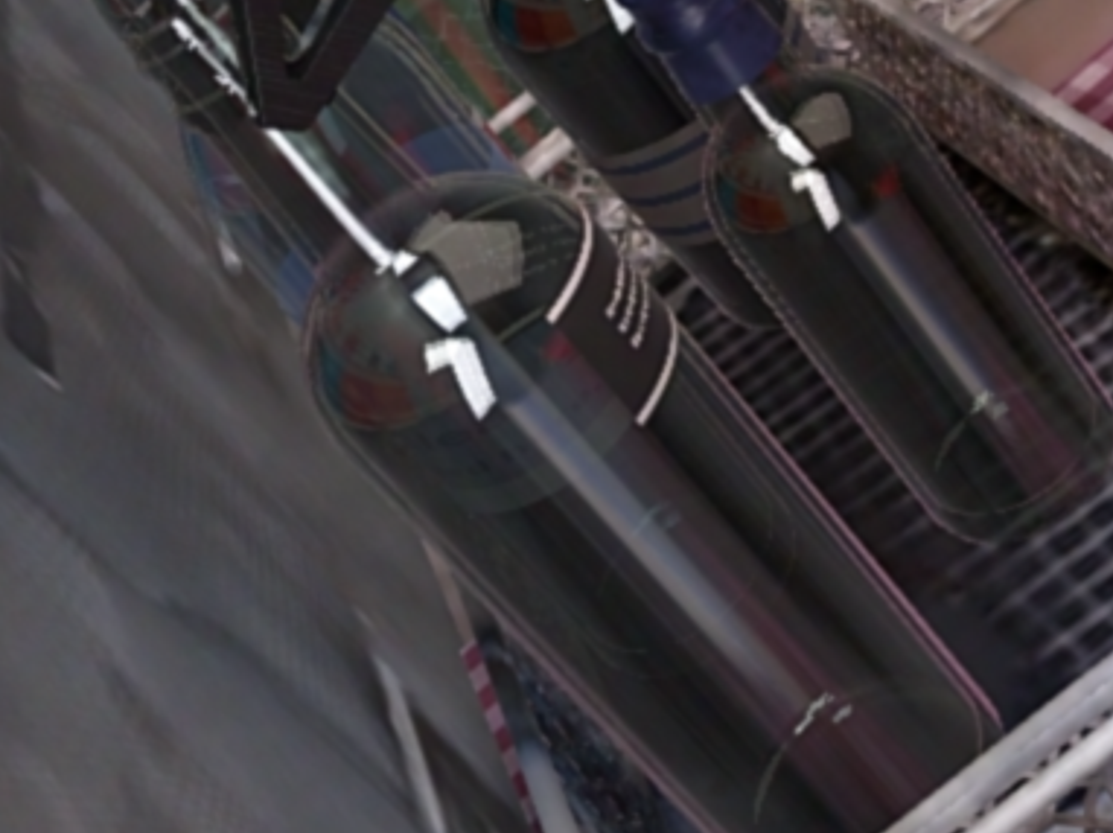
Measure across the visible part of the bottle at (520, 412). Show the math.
Physical size ≈ 7.4 cm
Opposite edges: (398, 512), (661, 298)
Apparent size = √((661 - 398)² + (512 - 298)²) = 339 px
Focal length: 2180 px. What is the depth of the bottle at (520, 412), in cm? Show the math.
Distance from the camera = focal length × physical size / apparent size = 2180 × 7.4 / 339 = 47.6 cm
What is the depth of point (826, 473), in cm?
68.4
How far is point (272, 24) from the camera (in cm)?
43.3
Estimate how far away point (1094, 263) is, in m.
0.682
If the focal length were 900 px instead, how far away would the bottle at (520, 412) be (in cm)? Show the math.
Distance from the camera = focal length × physical size / apparent size = 900 × 7.4 / 339 = 19.6 cm
